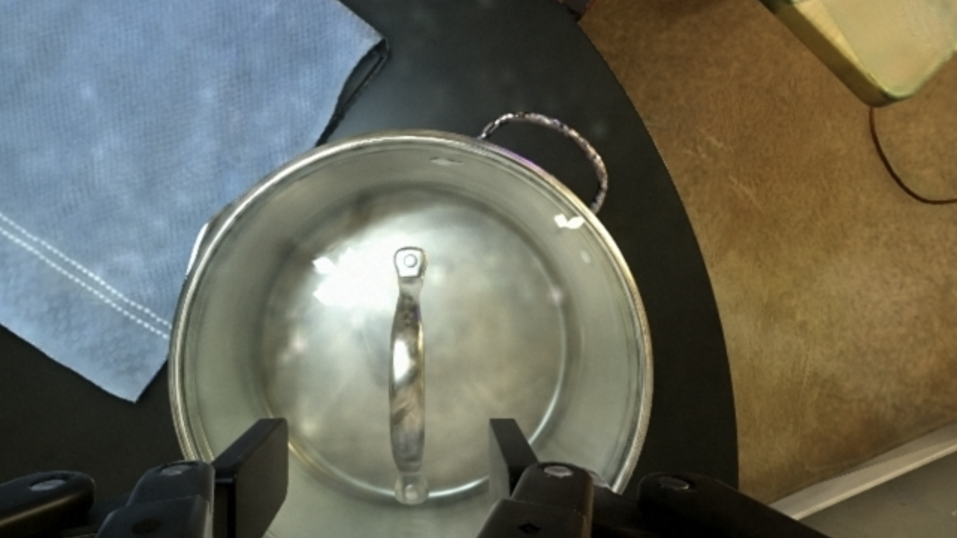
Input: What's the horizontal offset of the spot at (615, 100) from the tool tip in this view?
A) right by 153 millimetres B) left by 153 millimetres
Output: A)
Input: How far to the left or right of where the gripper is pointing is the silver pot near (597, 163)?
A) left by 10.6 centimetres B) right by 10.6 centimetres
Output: B)
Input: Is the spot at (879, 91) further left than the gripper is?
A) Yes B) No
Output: B)
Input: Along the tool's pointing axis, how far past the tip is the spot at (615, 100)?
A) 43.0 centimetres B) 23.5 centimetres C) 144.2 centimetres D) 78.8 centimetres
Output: B)
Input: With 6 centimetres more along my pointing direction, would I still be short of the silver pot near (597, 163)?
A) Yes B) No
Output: A)
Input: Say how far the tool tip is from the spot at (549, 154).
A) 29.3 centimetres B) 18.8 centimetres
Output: A)
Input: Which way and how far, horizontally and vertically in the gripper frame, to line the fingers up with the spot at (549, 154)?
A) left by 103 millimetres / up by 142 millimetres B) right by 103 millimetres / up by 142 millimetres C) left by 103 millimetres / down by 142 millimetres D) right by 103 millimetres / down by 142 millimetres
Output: B)
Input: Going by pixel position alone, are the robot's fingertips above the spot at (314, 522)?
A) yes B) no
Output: A)
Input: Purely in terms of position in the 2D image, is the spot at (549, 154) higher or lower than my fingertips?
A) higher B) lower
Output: A)
